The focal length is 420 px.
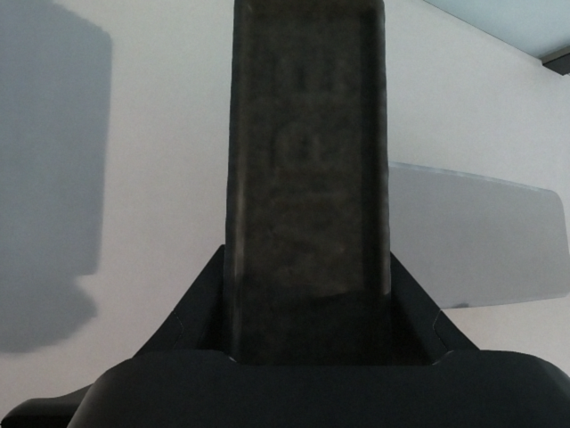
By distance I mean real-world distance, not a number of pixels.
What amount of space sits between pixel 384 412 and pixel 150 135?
23.2 cm

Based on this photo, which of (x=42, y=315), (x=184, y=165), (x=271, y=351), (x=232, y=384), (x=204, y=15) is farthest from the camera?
(x=204, y=15)

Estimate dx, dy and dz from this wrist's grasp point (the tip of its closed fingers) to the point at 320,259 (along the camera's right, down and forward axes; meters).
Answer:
(0.006, -0.001, -0.024)

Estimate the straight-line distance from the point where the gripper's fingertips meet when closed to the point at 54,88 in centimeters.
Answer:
16.0

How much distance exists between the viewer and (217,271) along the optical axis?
0.131 m

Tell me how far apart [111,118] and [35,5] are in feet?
0.216

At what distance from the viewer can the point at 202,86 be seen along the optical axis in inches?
10.27

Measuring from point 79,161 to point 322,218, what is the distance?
0.150 meters

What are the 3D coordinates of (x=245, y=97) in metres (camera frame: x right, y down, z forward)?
(-0.012, -0.037, 0.133)

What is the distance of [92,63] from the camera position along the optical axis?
227 mm

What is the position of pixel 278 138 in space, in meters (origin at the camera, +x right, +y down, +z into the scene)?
(-0.002, -0.023, 0.131)

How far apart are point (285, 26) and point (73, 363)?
0.593ft

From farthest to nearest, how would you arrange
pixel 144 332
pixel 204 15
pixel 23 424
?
1. pixel 204 15
2. pixel 144 332
3. pixel 23 424

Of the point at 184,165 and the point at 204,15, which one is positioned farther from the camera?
the point at 204,15

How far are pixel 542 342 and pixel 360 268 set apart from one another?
0.398 metres

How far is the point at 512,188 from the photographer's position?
1.047 feet

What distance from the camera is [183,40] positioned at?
0.258 metres

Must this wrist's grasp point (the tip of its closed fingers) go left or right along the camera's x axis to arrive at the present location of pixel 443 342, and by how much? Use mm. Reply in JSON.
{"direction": "right", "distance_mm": 36}

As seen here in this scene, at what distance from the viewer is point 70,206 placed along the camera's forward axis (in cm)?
21.2

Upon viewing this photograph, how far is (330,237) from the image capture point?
0.127 metres

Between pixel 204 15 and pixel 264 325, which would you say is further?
pixel 204 15

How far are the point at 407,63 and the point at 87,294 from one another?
31.3 centimetres

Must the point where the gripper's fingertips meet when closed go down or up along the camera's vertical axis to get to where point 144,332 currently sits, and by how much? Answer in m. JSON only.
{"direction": "down", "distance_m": 0.048}

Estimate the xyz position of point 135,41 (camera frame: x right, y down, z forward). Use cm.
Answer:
(-8.6, -9.9, 24.2)

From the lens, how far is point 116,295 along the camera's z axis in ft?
0.715

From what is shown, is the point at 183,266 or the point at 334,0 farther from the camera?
the point at 183,266

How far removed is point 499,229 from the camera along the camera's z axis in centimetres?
30.2
